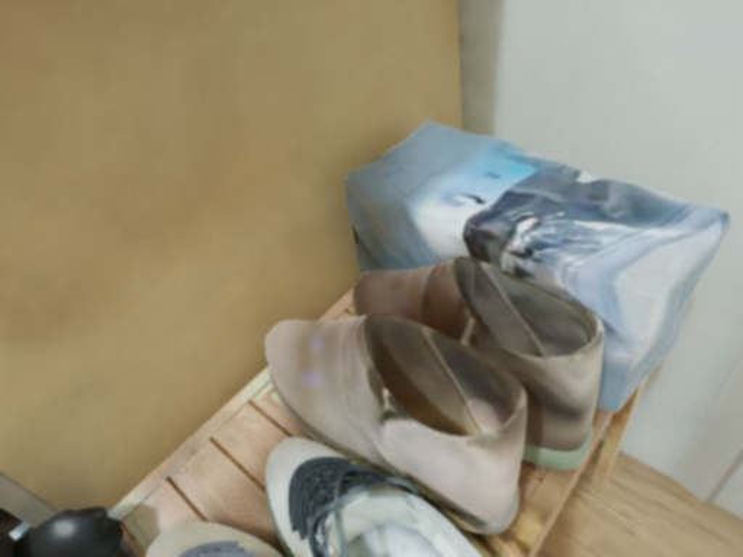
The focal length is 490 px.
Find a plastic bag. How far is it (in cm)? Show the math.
Pixel: (501, 202)
Opposite edges: (357, 167), (682, 319)
Span in the image = √((682 - 357)² + (319 - 167)²) = 359 px
Physical span ≈ 28.3 cm
Depth = focal length · physical span / span in the image = 490 · 28.3 / 359 = 38.6 cm
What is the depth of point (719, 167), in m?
0.46
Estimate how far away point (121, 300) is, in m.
0.36
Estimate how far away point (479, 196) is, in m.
0.39
